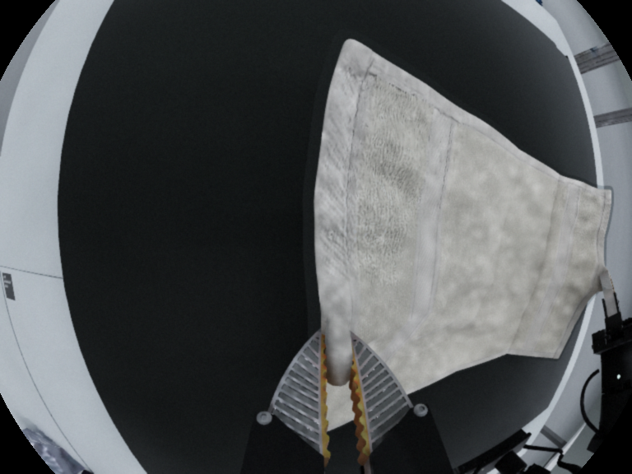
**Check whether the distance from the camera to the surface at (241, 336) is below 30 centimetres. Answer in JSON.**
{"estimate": true}

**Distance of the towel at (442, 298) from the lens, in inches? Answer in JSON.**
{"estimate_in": 5.9}

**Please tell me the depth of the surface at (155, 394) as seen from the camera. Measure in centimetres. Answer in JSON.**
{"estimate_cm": 19.8}

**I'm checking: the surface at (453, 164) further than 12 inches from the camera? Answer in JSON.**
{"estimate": false}

